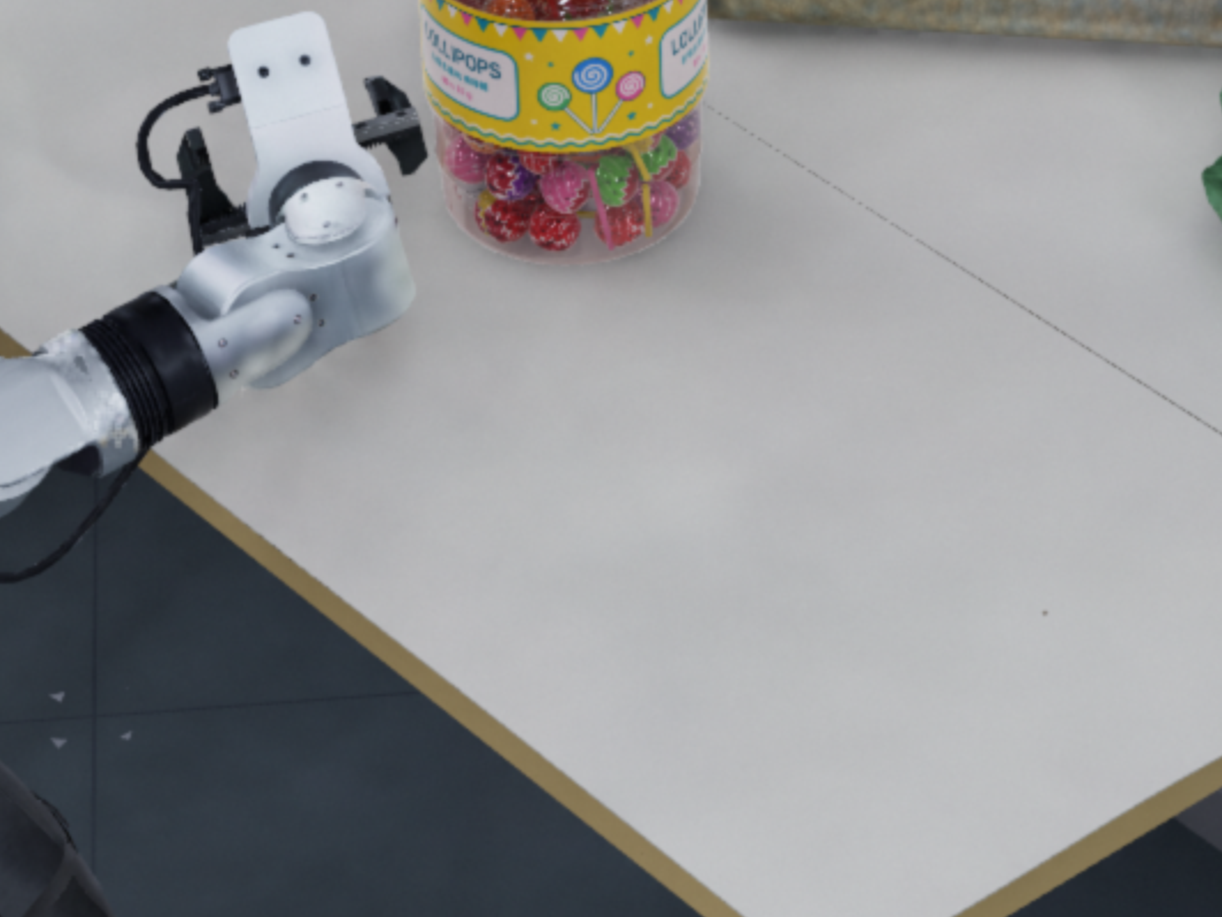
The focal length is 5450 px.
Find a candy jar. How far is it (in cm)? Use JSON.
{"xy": [511, 76], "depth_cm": 271.0}
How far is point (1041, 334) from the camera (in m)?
2.719
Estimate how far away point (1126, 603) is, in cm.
254.0
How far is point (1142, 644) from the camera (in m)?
2.514
